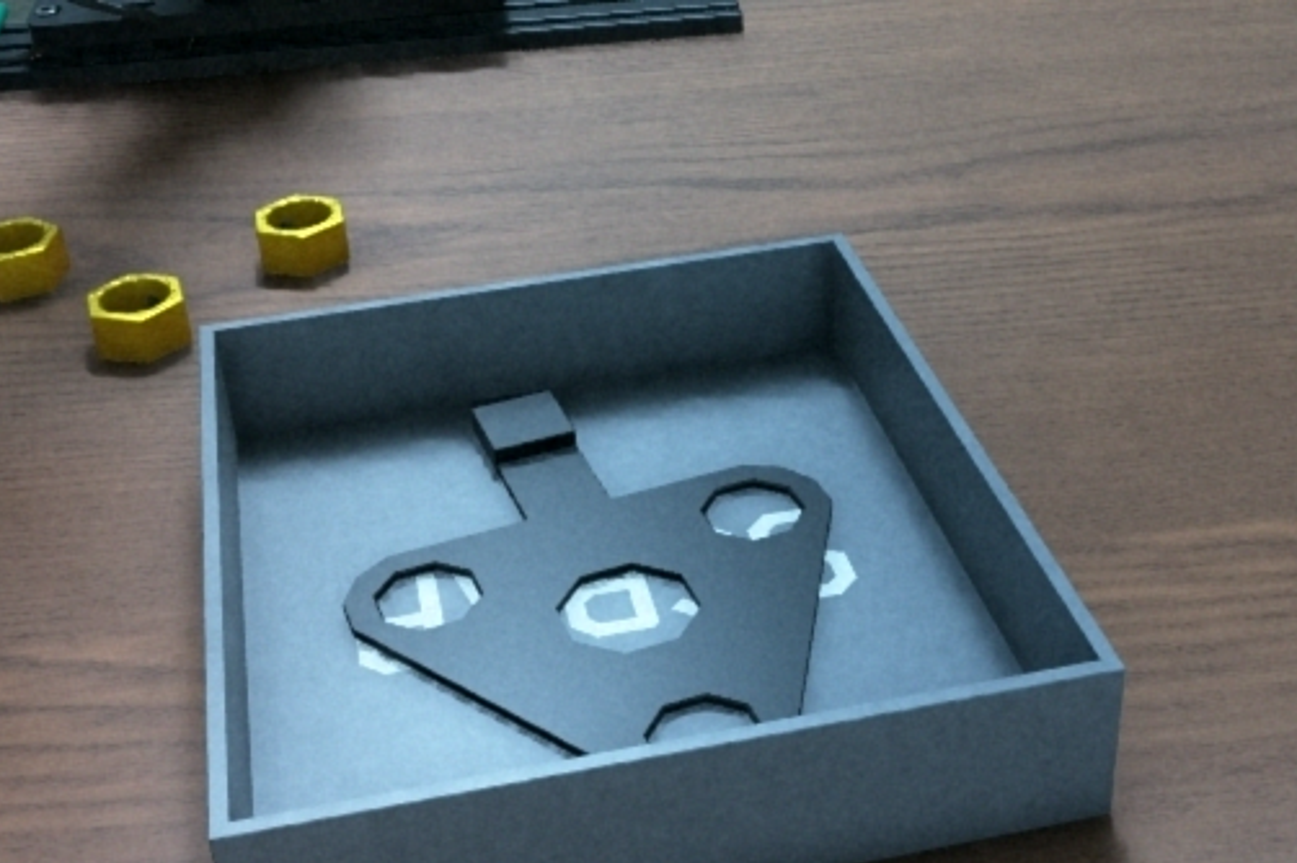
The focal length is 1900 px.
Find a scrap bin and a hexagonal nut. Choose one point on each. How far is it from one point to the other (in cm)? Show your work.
Scrap bin: pixel (313, 481), depth ≈ 53.7 cm
Hexagonal nut: pixel (288, 236), depth ≈ 64.5 cm
Difference in the image plane ≈ 8.8 cm
Depth difference = 64.5 - 53.7 = 10.8 cm
Total distance = sqrt(difference in the image plane^2 + depth difference^2) = sqrt(8.8^2 + 10.8^2) = 13.9 cm
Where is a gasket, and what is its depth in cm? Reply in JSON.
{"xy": [523, 644], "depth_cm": 46.8}
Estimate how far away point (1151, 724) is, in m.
0.45
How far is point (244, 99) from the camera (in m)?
0.79
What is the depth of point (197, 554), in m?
0.52
